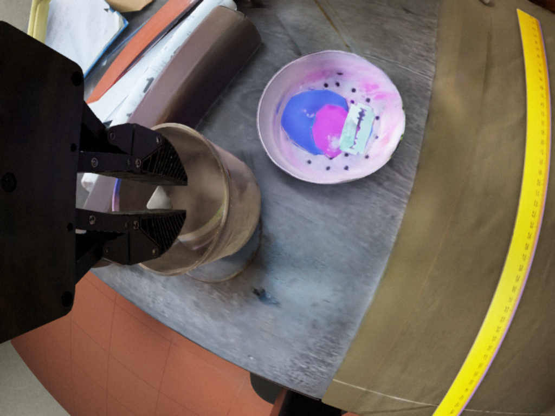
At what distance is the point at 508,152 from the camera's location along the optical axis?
180 mm

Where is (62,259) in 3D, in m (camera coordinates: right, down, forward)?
(-0.065, 0.015, 0.063)

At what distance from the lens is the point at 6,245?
43 millimetres

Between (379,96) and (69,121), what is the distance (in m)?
0.205

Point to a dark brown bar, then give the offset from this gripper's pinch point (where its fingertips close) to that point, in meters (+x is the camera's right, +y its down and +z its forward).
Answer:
(209,72), offset (0.020, -0.107, 0.017)

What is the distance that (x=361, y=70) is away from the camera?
18.8cm

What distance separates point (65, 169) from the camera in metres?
0.064

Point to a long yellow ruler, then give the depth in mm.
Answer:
(510, 299), 174 mm

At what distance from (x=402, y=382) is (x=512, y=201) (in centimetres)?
19.2

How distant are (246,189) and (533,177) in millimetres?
256

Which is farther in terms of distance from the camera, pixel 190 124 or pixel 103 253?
pixel 190 124

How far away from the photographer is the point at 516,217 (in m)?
0.175

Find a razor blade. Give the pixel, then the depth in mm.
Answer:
[365, 120], 205 mm

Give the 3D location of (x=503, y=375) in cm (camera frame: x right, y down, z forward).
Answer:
(23.3, 17.2, 17.3)

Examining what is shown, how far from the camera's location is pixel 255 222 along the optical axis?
0.219m

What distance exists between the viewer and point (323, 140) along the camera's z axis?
212 mm

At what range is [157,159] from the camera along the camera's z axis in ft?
0.470

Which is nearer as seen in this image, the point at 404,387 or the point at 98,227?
the point at 98,227

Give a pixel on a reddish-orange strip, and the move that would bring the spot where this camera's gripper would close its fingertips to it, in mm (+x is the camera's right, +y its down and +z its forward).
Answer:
[137,45], offset (-87, -183, 61)

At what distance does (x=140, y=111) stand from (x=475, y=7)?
0.356m

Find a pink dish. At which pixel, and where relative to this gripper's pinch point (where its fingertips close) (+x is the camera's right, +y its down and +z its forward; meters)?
[384, 144], offset (0.159, -0.041, 0.004)
